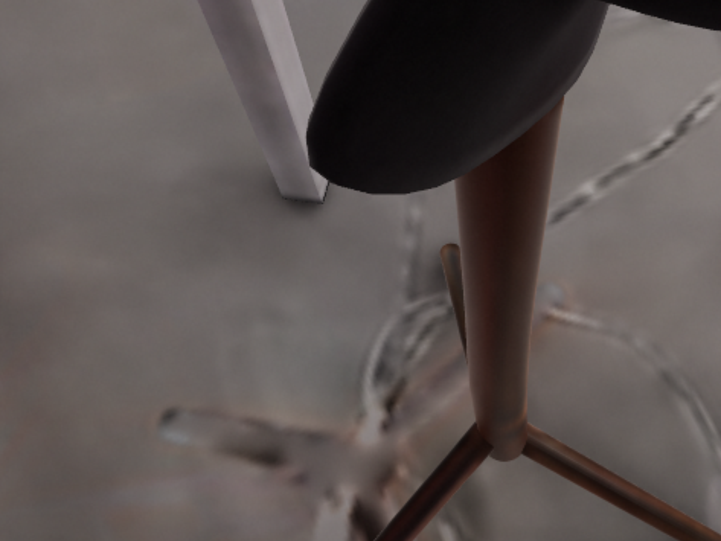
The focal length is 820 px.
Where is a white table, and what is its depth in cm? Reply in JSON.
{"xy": [235, 8], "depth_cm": 62.3}
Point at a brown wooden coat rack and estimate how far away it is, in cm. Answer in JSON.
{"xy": [519, 180], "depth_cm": 23.9}
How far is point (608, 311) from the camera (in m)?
0.844
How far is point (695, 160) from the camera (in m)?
0.924
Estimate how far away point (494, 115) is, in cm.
15.1
